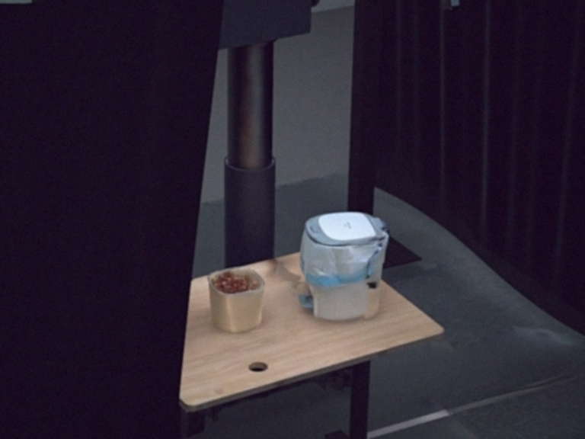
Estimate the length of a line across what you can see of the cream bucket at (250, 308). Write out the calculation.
Real span ≈ 14.1 cm
Edge pixels: (210, 307), (261, 311)
Span in pixels = √((261 − 210)² + (311 − 307)²) = 51 px
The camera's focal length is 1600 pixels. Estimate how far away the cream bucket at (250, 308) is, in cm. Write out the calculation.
Distance from the camera = focal length × real span ÷ span in pixels = 1600 × 14.1 ÷ 51 = 442.4 cm
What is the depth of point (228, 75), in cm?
469.8
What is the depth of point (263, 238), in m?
4.90
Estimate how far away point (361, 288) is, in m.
4.44
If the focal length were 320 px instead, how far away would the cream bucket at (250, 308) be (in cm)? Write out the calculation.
Distance from the camera = focal length × real span ÷ span in pixels = 320 × 14.1 ÷ 51 = 88.5 cm
